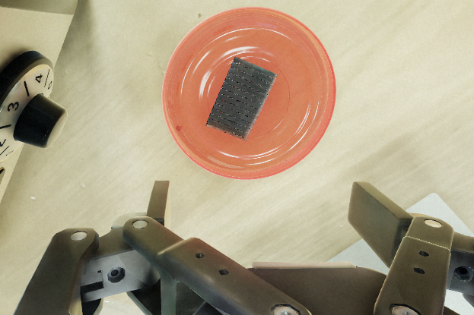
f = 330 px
(1) What's the distance from my viewpoint to the red round lid at (270,111)?
Solution: 18 cm
(2) how far till the fingertips are even with the spot at (362,240)
Solution: 3 cm
(3) what in-plane offset gets the end effector aligned with the spot at (362,240) in the wrist cam view
Solution: right by 8 cm, down by 5 cm
(4) To point my fingers straight at the red round lid at (270,111), up or down in my image?
Solution: up
(5) Gripper-to-spot at (18,150) alignment offset, please.
Solution: left by 12 cm, up by 2 cm
